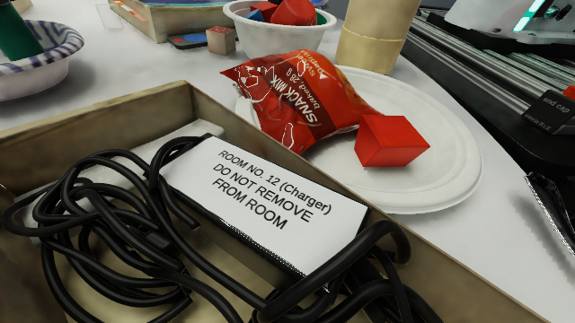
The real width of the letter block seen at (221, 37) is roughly 4.0 cm.
